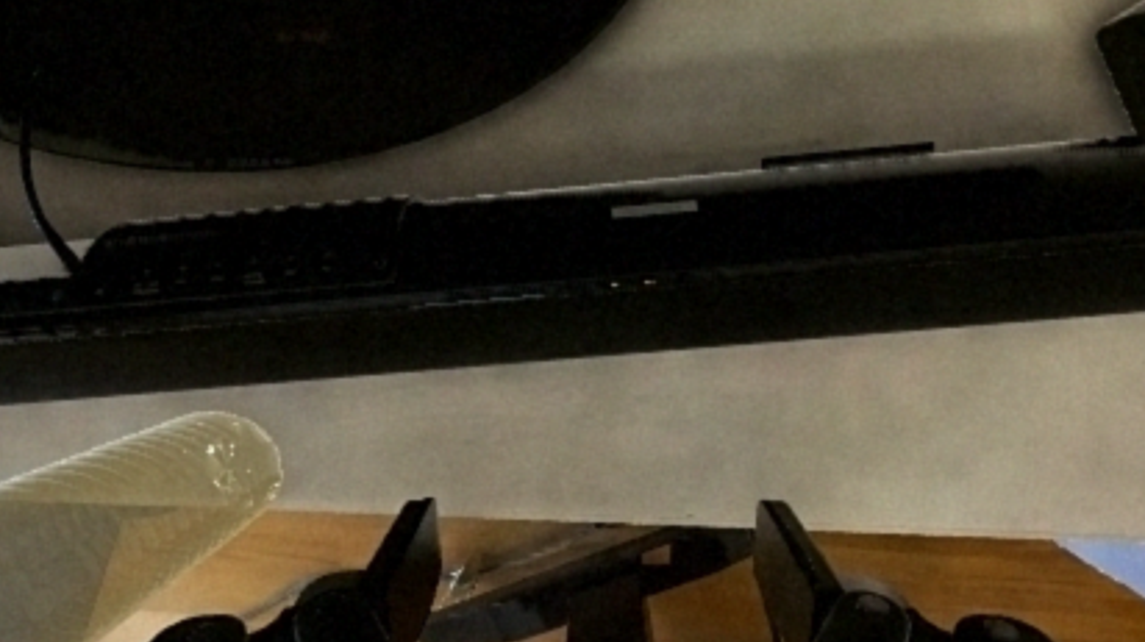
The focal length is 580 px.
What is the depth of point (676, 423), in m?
0.297
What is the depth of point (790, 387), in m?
0.292
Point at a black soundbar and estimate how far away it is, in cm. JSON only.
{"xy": [307, 273], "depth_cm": 19.9}
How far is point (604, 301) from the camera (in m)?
0.202
